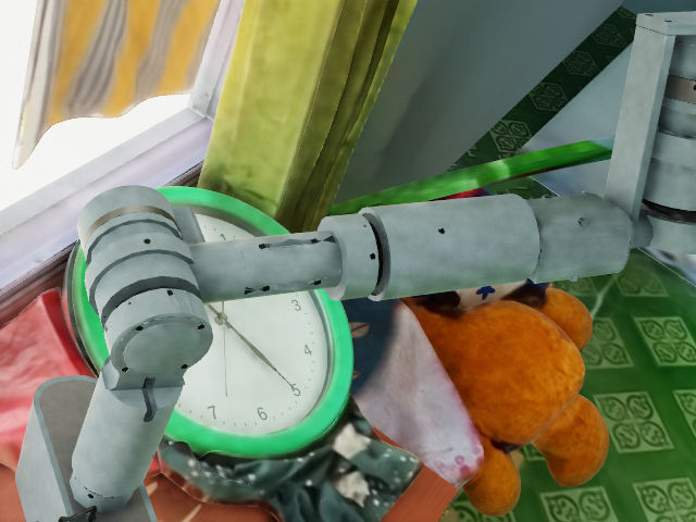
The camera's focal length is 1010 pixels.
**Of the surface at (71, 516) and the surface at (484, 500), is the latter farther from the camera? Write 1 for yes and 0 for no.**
1

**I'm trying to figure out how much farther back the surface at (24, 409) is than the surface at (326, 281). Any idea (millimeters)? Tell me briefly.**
Something like 219 mm.

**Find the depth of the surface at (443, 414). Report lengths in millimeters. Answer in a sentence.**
It's 1300 mm away.

